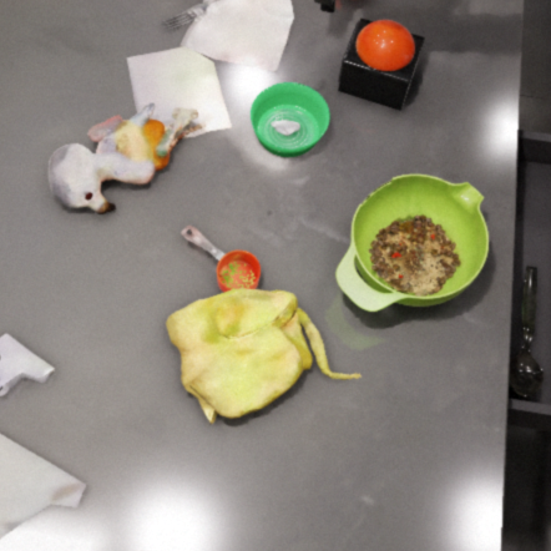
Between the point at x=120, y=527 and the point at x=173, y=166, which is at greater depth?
point at x=173, y=166
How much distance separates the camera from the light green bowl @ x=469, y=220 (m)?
1.35
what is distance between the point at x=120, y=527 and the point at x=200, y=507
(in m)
0.10
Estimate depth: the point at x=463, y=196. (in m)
1.34
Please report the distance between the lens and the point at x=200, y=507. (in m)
1.23
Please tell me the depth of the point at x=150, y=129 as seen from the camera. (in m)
1.39
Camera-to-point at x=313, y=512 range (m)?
1.24
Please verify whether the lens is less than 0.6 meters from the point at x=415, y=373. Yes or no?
No.
